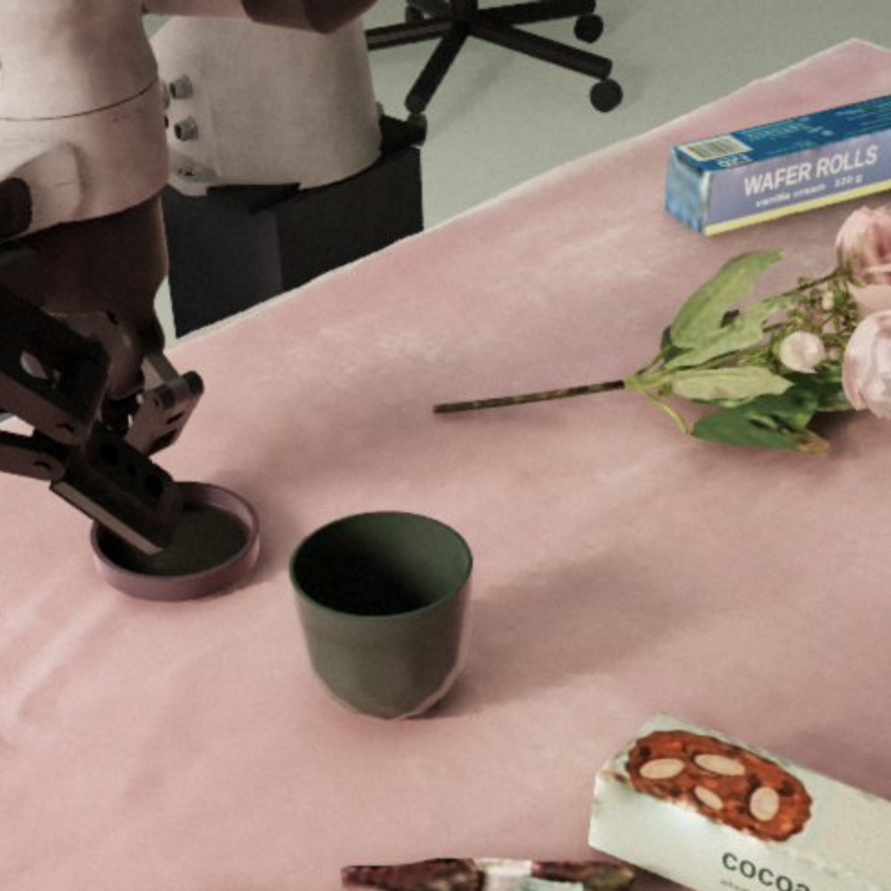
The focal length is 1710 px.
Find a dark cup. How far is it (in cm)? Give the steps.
Pixel: (364, 607)
Edge pixels: (380, 510), (380, 720)
Size in pixels = 720 − 510 = 210 px
True size ≈ 9.2 cm
Distance from the camera = focal length × true size ÷ size in pixels = 1710 × 9.2 ÷ 210 = 74.9 cm
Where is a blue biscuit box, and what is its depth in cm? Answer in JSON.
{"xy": [723, 194], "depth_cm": 108.0}
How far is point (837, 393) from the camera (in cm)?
90.7
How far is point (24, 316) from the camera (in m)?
0.428
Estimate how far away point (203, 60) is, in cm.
116.6
